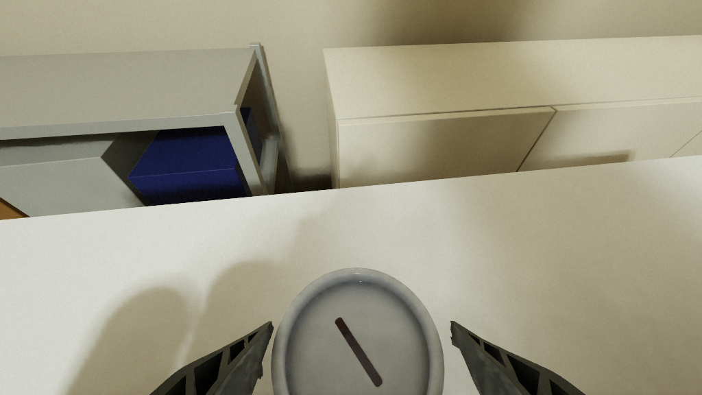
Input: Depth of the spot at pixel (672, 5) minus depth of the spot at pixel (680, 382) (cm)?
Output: approx. 67.4 cm
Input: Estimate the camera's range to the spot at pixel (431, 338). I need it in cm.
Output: approx. 10.7 cm
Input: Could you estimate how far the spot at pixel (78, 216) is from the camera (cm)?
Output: approx. 28.9 cm
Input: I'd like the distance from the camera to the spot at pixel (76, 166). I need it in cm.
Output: approx. 57.2 cm
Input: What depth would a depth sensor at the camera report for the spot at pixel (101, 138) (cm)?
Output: approx. 61.9 cm
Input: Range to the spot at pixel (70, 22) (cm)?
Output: approx. 67.5 cm
